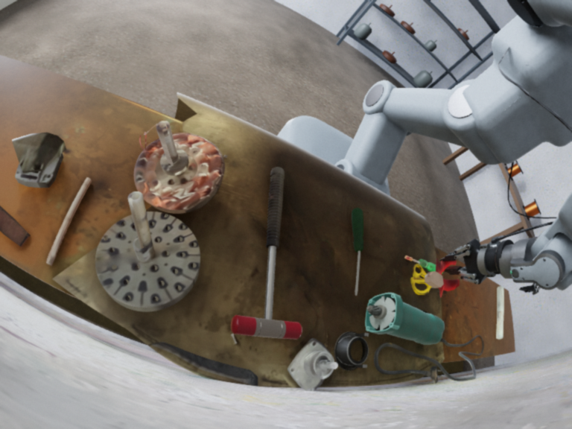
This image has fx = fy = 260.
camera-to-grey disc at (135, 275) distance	25.5 centimetres.
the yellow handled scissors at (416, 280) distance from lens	54.9 centimetres.
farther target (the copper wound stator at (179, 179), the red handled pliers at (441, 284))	The red handled pliers.
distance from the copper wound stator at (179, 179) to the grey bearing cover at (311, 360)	31.4 centimetres.
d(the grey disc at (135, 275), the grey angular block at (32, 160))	23.4 centimetres.
